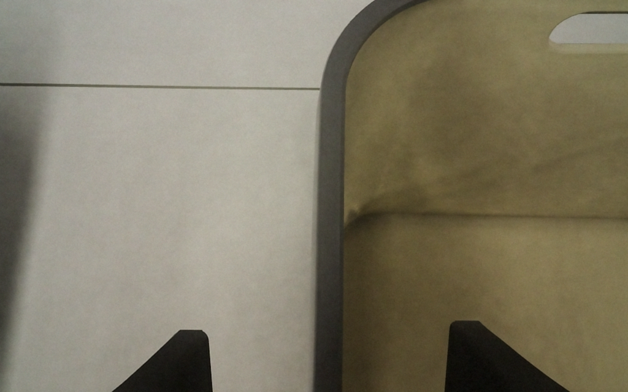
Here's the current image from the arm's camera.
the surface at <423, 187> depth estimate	32.1 cm.
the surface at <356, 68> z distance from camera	18.8 cm.
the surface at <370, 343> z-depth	34.4 cm.
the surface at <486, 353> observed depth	9.8 cm.
